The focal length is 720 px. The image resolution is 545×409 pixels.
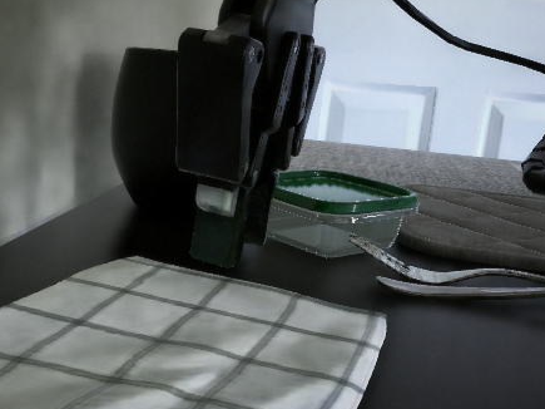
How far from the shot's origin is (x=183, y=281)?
337 mm

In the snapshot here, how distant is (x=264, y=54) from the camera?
29.0 cm

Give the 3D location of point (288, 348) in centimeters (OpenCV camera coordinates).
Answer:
(0.6, 5.6, 28.0)

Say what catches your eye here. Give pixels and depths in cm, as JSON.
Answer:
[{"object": "silver fork", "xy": [420, 274], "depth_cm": 40.3}, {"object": "silver spoon", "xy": [469, 291], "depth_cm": 36.9}]

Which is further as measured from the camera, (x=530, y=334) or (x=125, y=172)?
(x=125, y=172)

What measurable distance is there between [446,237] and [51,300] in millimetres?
262

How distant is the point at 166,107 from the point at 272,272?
138mm

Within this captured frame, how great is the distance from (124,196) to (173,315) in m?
0.25

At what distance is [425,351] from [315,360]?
0.06 meters

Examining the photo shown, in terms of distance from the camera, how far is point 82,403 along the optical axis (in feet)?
0.71

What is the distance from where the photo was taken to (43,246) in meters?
0.39

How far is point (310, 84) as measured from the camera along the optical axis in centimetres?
37.2

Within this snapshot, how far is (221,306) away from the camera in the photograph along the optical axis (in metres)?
0.31

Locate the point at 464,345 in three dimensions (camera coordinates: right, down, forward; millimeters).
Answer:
(82, 60, 314)

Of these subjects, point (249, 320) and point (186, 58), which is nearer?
point (186, 58)

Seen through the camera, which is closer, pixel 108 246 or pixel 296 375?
pixel 296 375

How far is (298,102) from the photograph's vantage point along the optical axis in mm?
337

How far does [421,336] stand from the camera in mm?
319
